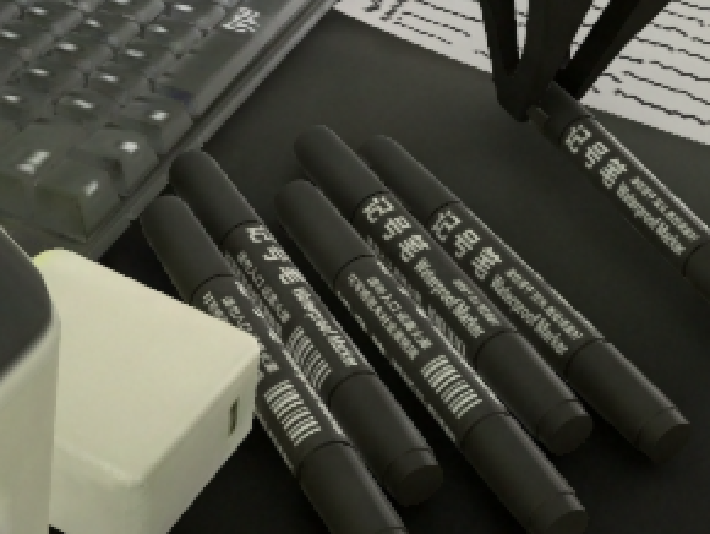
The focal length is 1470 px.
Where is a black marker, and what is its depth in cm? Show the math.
Pixel: (556, 118)
Edges: (542, 134), (574, 98)
Span in pixels = √((574 − 542)² + (134 − 98)²) = 48 px
Actual span ≈ 1.5 cm
Depth = focal length × actual span / span in pixels = 1470 × 1.5 / 48 = 45.9 cm
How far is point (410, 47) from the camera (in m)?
0.525
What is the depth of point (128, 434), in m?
0.315
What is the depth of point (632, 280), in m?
0.423
